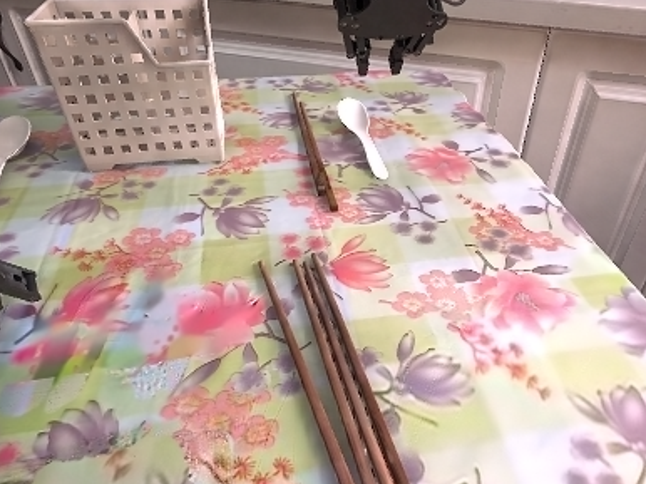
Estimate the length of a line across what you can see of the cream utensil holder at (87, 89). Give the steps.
Actual span ~ 15.1 cm
Edge pixels: (52, 86), (215, 73)
Apparent span = sqrt((215 - 52)**2 + (86 - 73)**2) = 164 px
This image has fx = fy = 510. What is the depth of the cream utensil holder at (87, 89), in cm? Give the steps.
Depth = focal length * actual span / apparent span = 510 * 15.1 / 164 = 47.0 cm
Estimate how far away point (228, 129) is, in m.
0.64
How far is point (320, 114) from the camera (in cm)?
68.0
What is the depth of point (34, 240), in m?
0.46
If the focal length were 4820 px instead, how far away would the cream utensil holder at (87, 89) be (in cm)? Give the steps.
Depth = focal length * actual span / apparent span = 4820 * 15.1 / 164 = 443.8 cm
